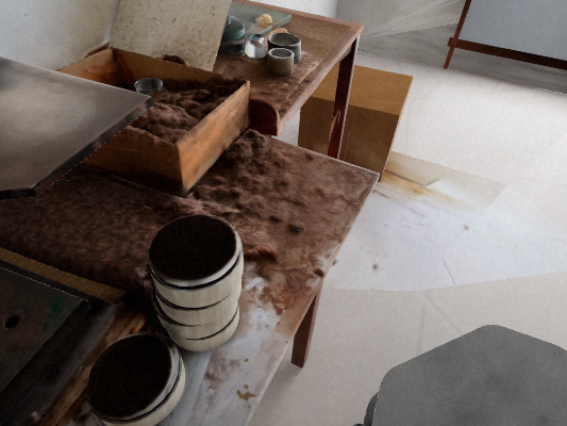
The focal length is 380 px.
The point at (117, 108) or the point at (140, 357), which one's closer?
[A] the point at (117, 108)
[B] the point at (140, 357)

[A]

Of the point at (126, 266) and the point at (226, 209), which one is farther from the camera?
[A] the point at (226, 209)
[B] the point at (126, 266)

[A]

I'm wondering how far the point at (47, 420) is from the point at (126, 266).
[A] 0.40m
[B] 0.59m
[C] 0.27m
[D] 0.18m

[D]

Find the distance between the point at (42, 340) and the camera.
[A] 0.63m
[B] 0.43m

[B]

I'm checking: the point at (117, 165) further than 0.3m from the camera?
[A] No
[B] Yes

[B]

